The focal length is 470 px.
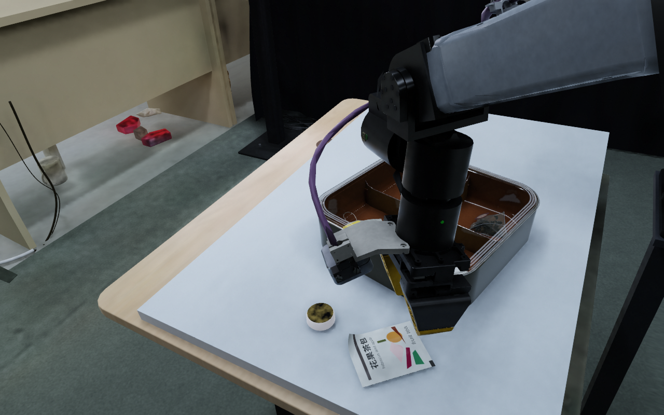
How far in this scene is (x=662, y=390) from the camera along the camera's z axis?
3.708 feet

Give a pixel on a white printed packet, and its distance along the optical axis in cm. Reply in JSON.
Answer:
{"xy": [377, 349], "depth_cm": 54.8}

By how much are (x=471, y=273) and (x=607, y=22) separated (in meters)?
0.388

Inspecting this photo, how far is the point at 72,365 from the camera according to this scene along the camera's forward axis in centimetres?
128.6

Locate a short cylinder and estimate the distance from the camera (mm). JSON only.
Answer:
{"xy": [321, 320], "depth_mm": 579}

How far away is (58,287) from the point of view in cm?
154.7

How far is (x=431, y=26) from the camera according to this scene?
1818 mm

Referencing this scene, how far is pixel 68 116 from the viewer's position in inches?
69.15

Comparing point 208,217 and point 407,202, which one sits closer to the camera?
point 407,202

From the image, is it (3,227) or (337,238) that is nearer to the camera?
(337,238)

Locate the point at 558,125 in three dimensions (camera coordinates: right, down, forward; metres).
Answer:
(0.484, -0.175, 1.006)

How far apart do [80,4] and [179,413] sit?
139.7 cm

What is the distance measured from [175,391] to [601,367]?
3.231 feet

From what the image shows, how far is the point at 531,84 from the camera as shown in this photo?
0.887 feet

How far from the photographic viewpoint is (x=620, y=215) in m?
1.693

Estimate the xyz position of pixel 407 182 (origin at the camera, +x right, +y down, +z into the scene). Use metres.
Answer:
(0.068, -0.023, 0.426)

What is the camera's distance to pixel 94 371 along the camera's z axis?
1.266 meters

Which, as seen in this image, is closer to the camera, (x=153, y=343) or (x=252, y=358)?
(x=252, y=358)

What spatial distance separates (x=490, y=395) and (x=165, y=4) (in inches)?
80.00
